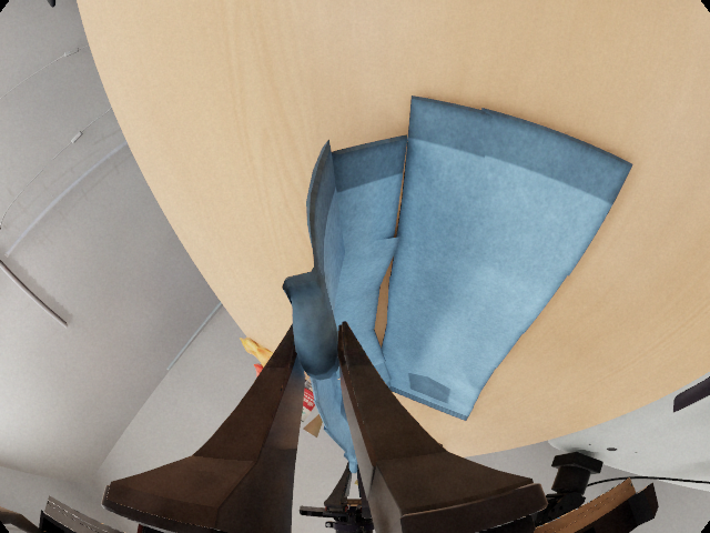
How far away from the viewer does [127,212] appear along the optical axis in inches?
54.18

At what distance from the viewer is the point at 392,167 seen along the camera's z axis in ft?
0.523

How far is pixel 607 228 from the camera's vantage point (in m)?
0.122

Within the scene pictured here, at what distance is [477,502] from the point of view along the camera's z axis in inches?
1.37

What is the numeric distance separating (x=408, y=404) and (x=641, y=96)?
23.03 inches

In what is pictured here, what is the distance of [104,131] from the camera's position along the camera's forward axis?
41.01 inches

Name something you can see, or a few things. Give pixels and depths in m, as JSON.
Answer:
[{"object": "trousers", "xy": [465, 229], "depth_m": 0.176}]

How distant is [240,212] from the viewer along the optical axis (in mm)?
331

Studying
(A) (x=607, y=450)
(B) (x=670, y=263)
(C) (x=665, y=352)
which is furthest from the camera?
(A) (x=607, y=450)

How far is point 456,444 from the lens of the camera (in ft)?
2.060

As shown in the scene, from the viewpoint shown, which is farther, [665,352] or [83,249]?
[83,249]

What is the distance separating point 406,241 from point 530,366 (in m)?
0.180

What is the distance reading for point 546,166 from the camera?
4.68 inches

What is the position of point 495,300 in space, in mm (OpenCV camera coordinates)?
(104, 25, 205)

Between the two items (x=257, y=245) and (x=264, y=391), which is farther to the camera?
(x=257, y=245)

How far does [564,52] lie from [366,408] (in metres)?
0.150

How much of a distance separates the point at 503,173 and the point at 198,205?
39.7cm

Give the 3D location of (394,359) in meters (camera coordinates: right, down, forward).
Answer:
(0.053, 0.124, 0.387)
